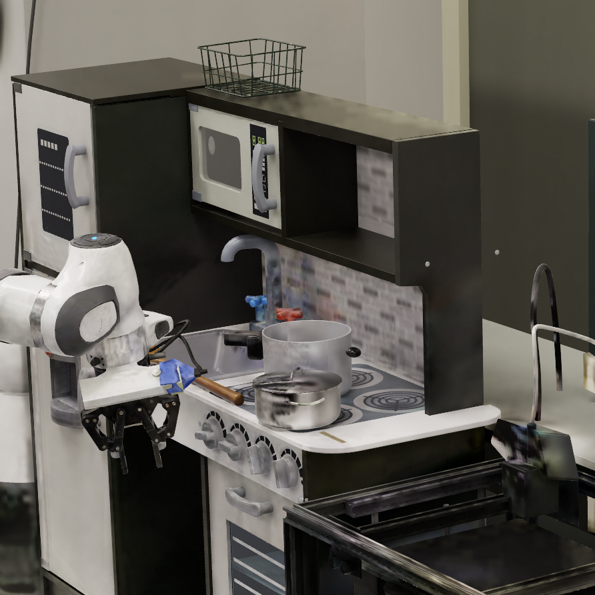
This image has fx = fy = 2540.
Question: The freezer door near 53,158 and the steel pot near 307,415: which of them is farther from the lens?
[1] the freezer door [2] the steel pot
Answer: [1] the freezer door

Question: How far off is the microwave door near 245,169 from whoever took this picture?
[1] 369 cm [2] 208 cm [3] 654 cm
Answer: [1] 369 cm

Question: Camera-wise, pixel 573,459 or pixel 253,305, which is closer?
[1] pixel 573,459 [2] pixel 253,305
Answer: [1] pixel 573,459

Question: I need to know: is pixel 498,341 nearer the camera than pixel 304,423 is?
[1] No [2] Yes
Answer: [1] No

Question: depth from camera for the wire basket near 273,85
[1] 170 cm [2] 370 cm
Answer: [2] 370 cm

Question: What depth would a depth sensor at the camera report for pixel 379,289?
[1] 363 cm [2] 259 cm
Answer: [1] 363 cm

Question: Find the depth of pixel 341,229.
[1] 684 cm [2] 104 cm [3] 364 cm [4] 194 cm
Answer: [3] 364 cm

